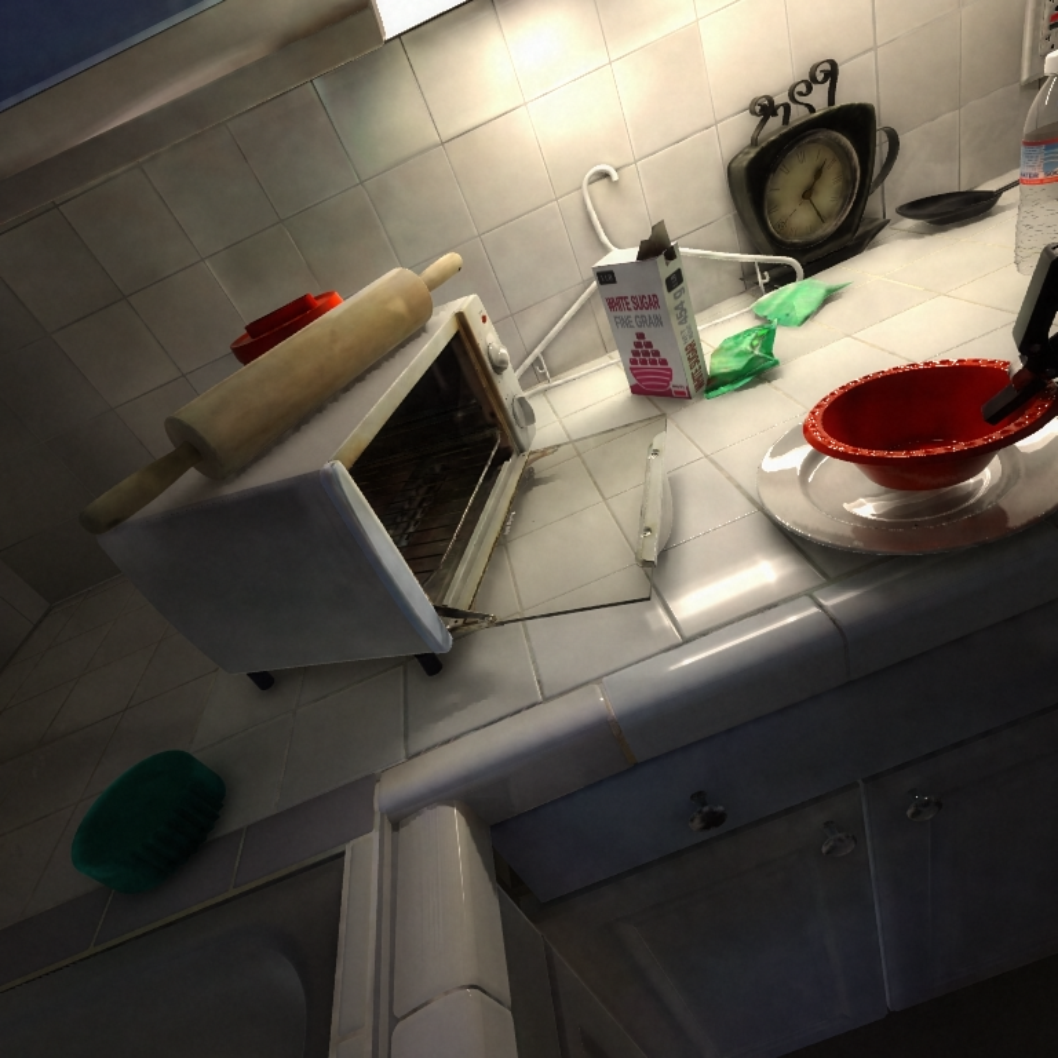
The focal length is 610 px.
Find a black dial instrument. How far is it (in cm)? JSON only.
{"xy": [830, 168], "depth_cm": 78.6}
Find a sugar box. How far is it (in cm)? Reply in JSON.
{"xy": [635, 289], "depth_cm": 67.5}
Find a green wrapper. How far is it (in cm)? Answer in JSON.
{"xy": [785, 310], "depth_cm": 78.3}
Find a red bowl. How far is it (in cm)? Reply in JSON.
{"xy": [894, 430], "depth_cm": 48.2}
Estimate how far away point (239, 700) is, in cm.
59.5
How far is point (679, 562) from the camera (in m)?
0.513
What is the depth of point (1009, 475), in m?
0.438
